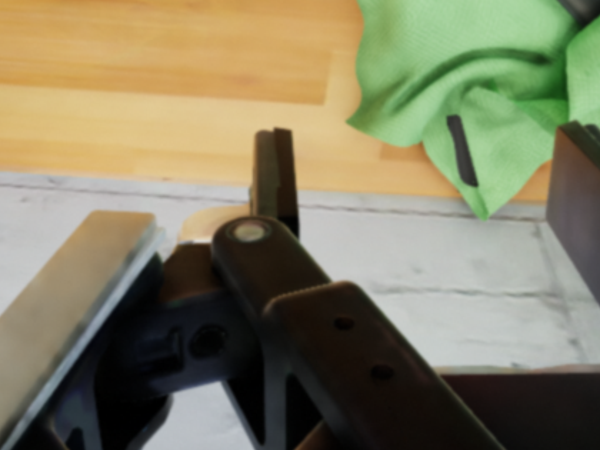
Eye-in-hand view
Before approaching pixel (x=12, y=173), how far must I move horizontally and vertically to be lined up?
Answer:
You'd go 15.3 centimeters to the left and 12.0 centimeters down.
how far in front of the tool tip is pixel (x=12, y=173), along the approach
Answer:
That'd be 23.2 centimeters.
